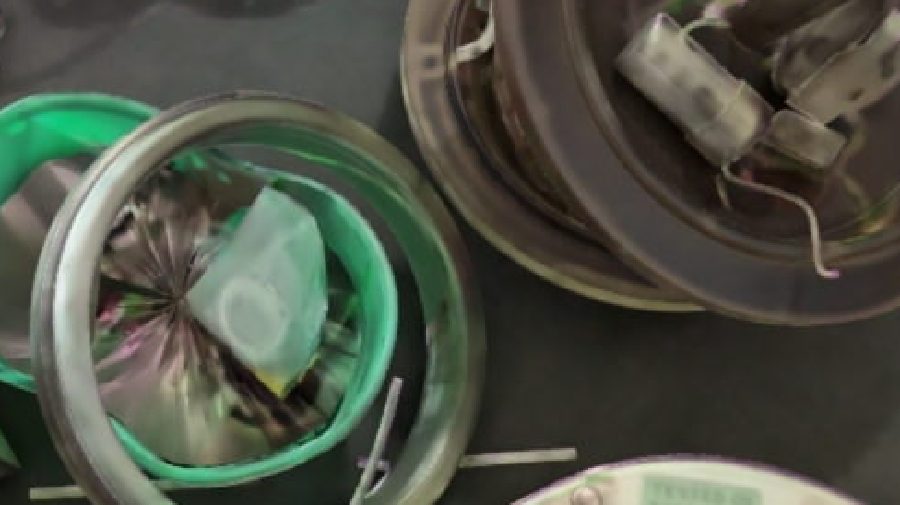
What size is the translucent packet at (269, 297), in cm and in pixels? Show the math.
Physical size ≈ 5.0 cm
Opposite edges: (230, 351), (318, 232)
Size in pixels = √((318 − 230)² + (351 − 232)²) = 148 px
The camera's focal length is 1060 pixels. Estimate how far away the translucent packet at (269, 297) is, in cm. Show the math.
Distance from the camera = focal length × physical size / size in pixels = 1060 × 5.0 / 148 = 35.8 cm
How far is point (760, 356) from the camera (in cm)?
39.7
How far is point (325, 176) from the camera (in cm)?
42.0
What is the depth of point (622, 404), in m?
0.388
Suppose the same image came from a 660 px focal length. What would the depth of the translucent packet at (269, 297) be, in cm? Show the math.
Distance from the camera = focal length × physical size / size in pixels = 660 × 5.0 / 148 = 22.3 cm
